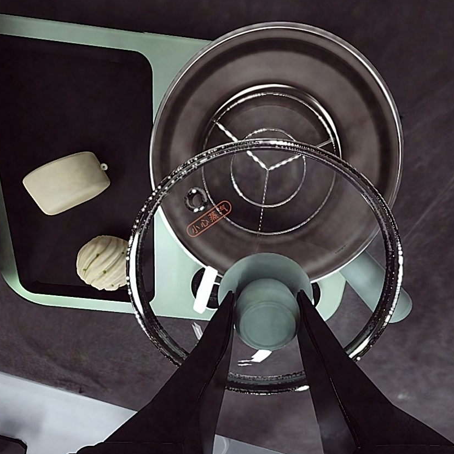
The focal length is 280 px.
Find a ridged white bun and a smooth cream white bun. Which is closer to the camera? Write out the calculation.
Ridged white bun: pixel (97, 268), depth ~ 25.9 cm
Smooth cream white bun: pixel (77, 178), depth ~ 23.1 cm
Comparison: 23.1 < 25.9
Closer to the camera: smooth cream white bun
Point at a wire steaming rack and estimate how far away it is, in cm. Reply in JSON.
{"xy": [329, 141], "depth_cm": 22.2}
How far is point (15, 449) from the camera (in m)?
0.439
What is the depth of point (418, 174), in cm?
31.2
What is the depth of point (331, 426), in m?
0.096
